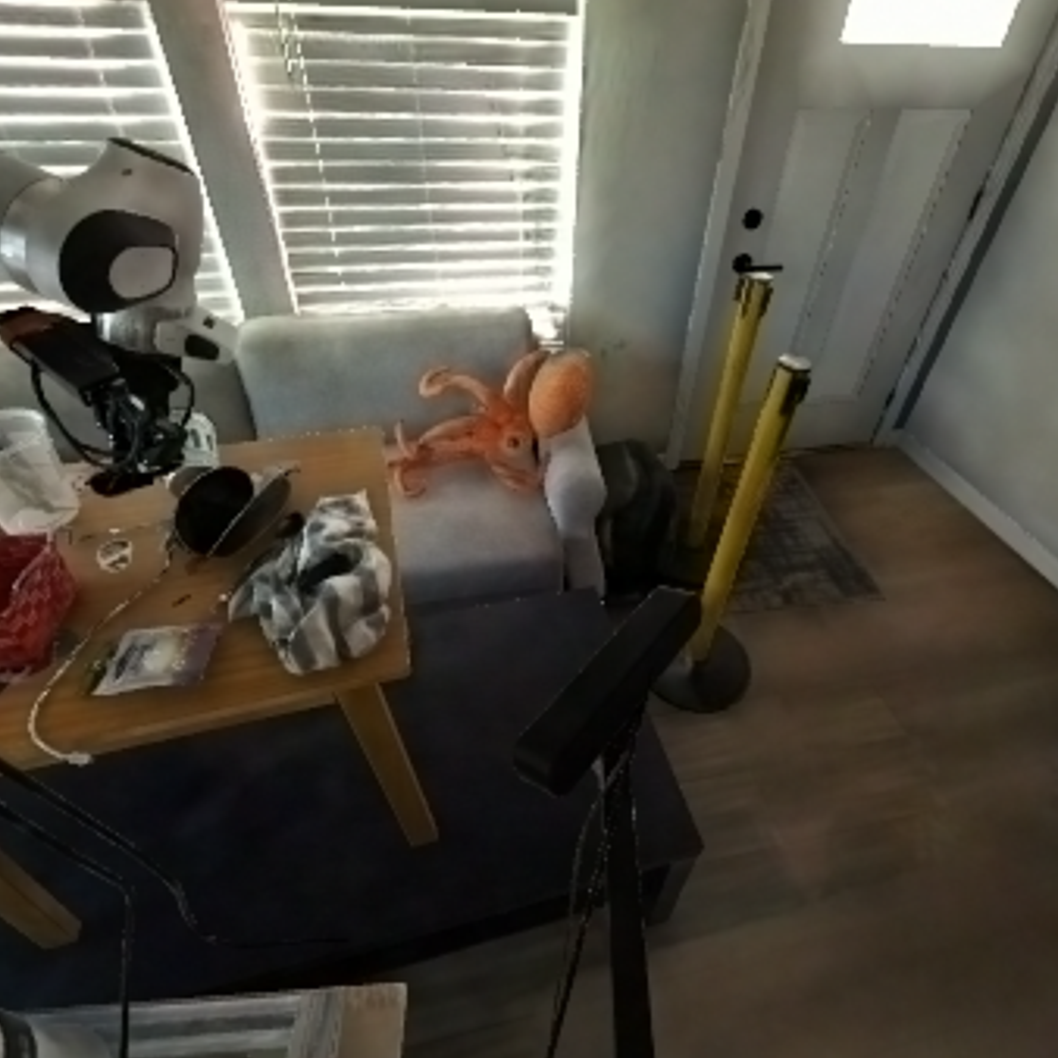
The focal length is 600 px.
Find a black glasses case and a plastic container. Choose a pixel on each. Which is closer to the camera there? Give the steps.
Black glasses case: pixel (211, 514), depth ≈ 83.3 cm
Plastic container: pixel (26, 474), depth ≈ 75.2 cm
Comparison: 75.2 < 83.3
Closer to the camera: plastic container
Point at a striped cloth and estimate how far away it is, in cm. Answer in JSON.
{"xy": [358, 599], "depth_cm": 67.2}
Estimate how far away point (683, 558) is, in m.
2.064
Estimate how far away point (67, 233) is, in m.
0.452
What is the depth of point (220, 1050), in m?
0.556
